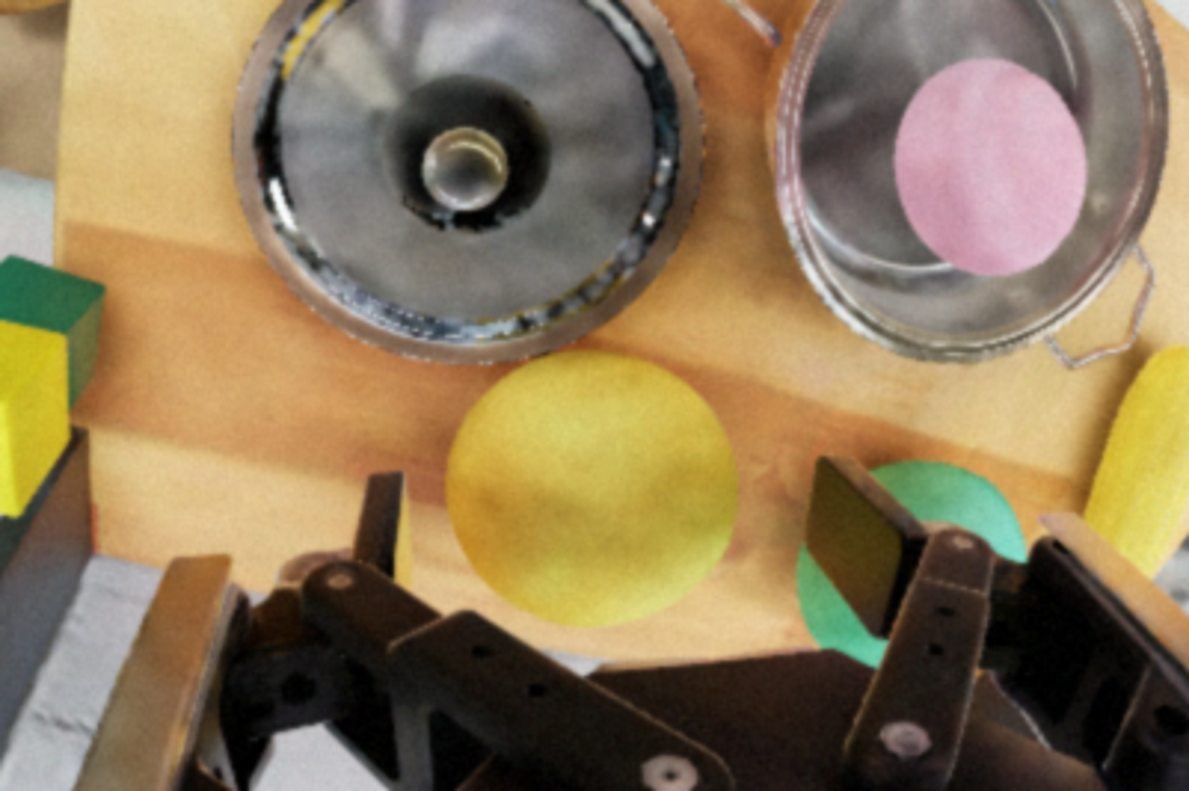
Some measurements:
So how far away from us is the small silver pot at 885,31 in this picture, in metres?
About 0.143 m from the camera.
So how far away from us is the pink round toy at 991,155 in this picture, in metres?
About 0.113 m from the camera.
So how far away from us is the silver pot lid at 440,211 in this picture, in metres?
About 0.167 m from the camera.
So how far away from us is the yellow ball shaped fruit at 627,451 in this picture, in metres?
About 0.150 m from the camera.
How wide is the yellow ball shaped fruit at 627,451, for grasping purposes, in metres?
0.060 m, roughly.
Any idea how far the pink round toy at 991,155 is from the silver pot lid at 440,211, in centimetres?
Around 11.1 cm.
